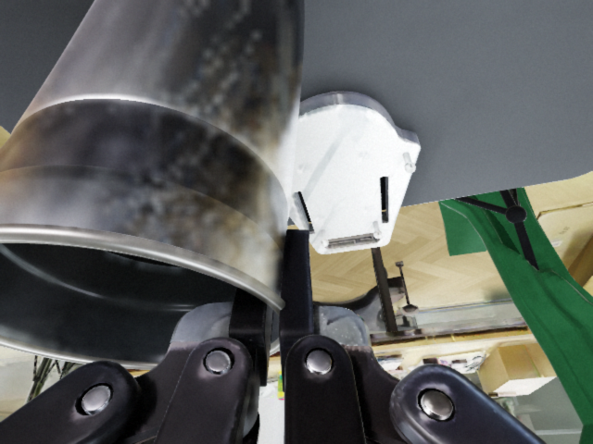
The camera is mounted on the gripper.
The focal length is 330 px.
How far from the camera would you say the white mounting plate located at (x=363, y=153) is? Measure in centimeters. 37.5
What's the camera depth reading for the point at (x=422, y=137)? Measure in centimeters. 38.8
Camera distance of the point at (x=67, y=332)? Measure in centimeters. 10.5
Which is at less depth: the point at (x=447, y=6) or the point at (x=345, y=150)? point at (x=447, y=6)
The point at (x=516, y=127) closer than the point at (x=493, y=60)? Yes or no? no
From where this photo was taken, how far away is the point at (x=430, y=18)? Measure in centimeters. 28.4
how far away is the point at (x=345, y=150) from the point at (x=67, y=332)
Measure in centimeters. 31.6
